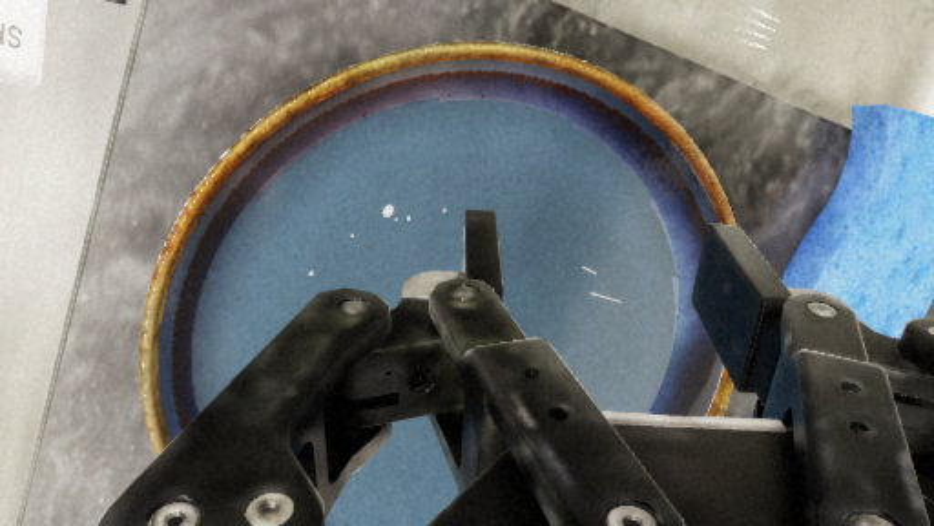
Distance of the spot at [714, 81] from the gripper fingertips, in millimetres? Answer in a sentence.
It measures 164 millimetres.
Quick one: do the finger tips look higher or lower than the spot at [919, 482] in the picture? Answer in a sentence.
The finger tips are higher in the picture.
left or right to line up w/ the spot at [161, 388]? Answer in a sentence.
It's left for the spot at [161, 388].
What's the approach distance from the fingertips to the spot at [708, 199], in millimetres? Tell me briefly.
Around 98 millimetres forward.
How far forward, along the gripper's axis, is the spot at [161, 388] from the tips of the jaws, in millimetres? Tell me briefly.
Around 35 millimetres to go.
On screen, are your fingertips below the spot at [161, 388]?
Nope.
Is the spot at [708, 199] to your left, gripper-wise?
nope
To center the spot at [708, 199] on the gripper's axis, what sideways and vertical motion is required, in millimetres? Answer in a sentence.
Go 59 millimetres right and 26 millimetres down.
